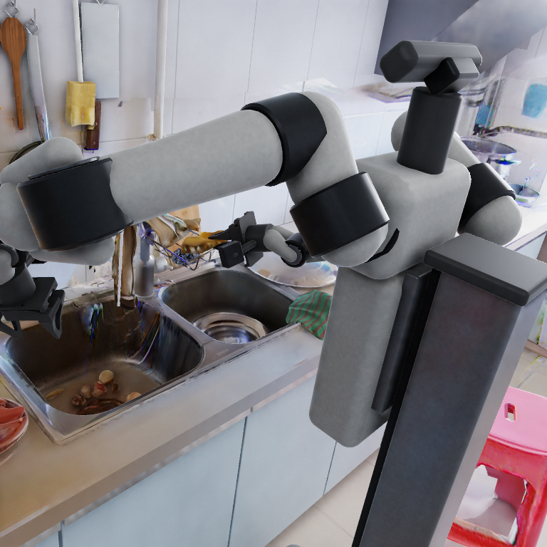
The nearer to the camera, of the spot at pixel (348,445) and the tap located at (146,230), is the spot at pixel (348,445).
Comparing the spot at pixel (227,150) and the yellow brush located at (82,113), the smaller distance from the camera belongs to the spot at pixel (227,150).
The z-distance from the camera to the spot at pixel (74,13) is 1.098 m.
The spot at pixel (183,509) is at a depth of 1.153 m.
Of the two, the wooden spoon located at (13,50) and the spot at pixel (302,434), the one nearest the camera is the wooden spoon located at (13,50).
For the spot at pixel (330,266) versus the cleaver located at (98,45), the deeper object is the spot at pixel (330,266).
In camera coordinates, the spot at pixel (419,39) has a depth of 1.817 m.
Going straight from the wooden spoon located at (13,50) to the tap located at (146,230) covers 0.451 m.
